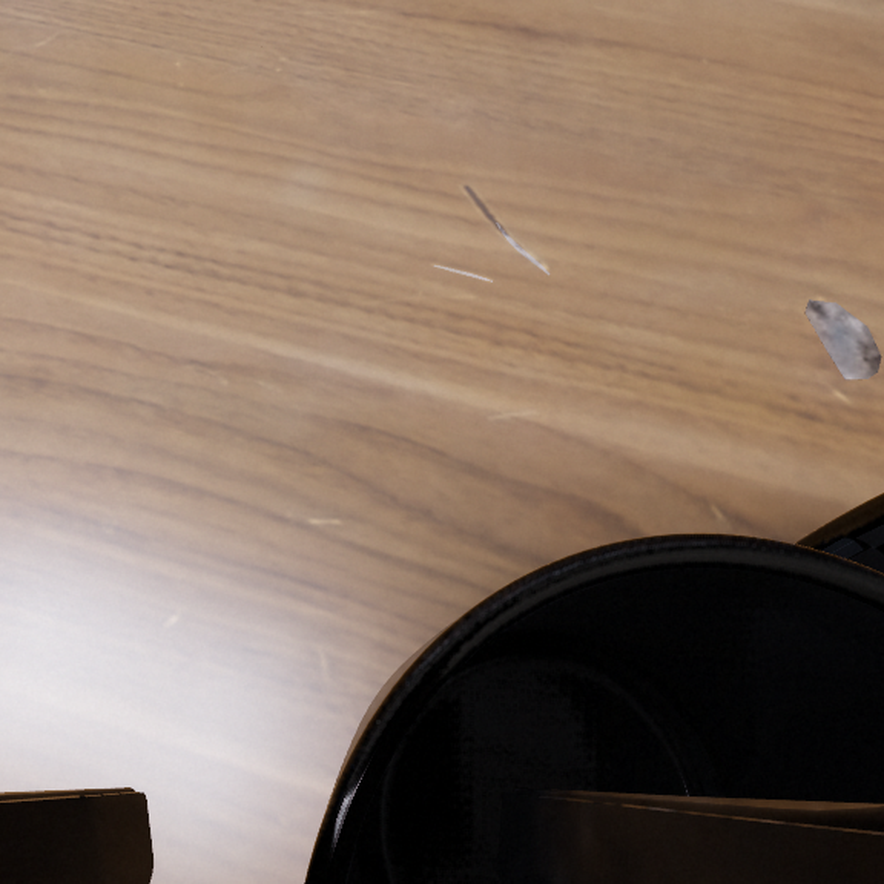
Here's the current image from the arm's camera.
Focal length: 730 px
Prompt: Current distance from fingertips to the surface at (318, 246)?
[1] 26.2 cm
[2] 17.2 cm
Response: [2] 17.2 cm

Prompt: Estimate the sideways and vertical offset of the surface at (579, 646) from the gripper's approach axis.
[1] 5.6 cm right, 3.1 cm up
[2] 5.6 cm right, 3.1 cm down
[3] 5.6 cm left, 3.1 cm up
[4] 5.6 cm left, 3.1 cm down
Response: [2] 5.6 cm right, 3.1 cm down

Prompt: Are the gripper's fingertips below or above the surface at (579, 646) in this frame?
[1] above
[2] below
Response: [2] below

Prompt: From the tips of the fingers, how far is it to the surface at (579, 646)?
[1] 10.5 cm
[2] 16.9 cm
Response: [1] 10.5 cm

